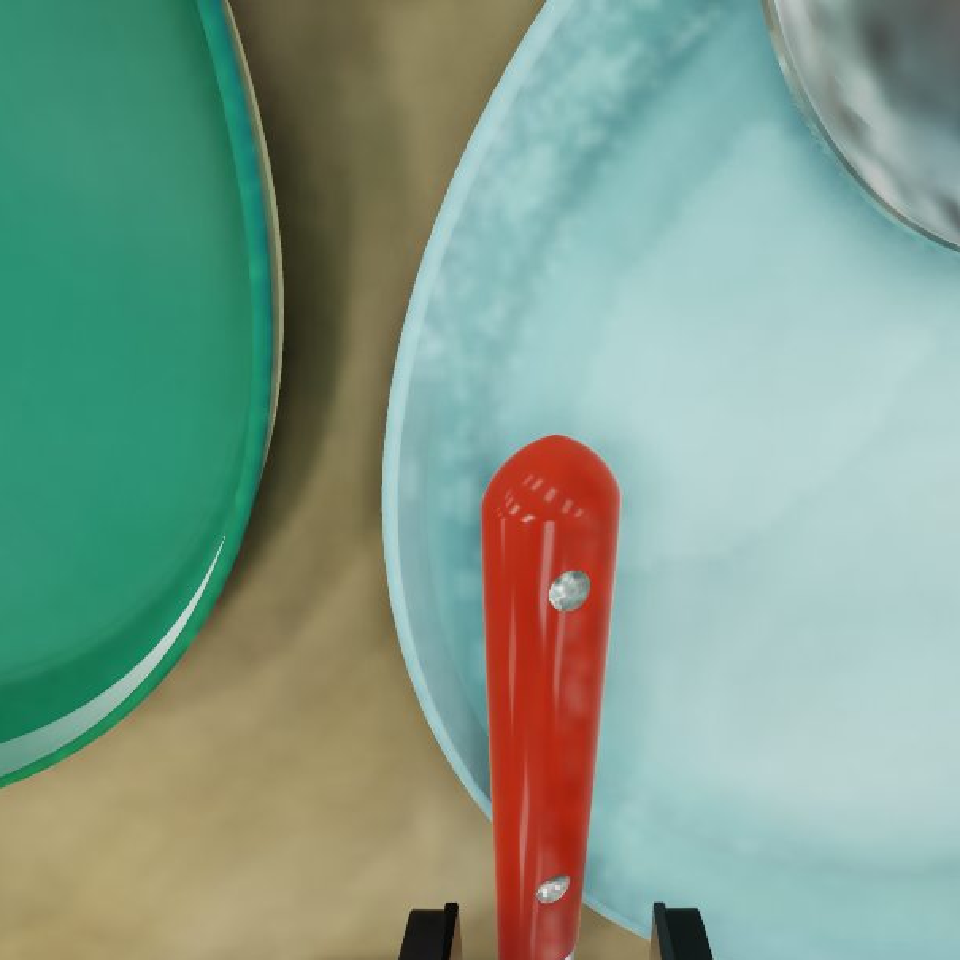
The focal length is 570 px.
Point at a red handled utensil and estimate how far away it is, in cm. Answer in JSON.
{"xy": [549, 560], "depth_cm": 6.4}
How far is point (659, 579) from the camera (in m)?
0.10
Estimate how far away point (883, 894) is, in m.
0.12
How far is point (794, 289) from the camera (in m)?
0.08
